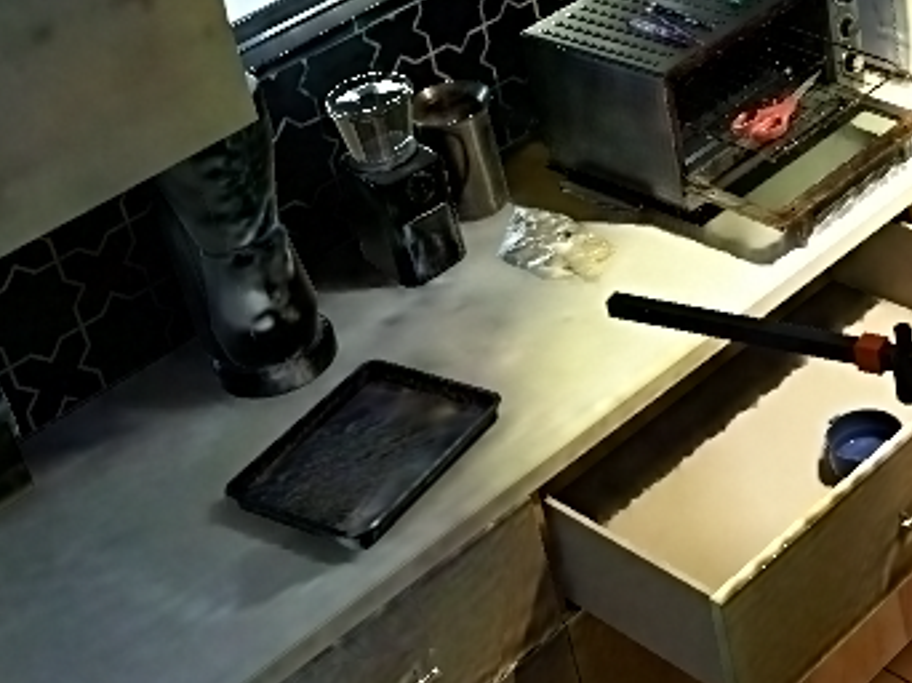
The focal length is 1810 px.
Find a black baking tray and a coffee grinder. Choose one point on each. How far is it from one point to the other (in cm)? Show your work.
Black baking tray: at (380, 457), depth ≈ 227.9 cm
Coffee grinder: at (388, 190), depth ≈ 254.3 cm
Difference across the image ≈ 32.1 cm
Depth difference = 254.3 - 227.9 = 26.4 cm
Distance = sqrt(difference across the image^2 + depth difference^2) = sqrt(32.1^2 + 26.4^2) = 41.6 cm
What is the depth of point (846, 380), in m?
2.65
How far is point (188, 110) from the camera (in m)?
2.12
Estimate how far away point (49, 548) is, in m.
2.22
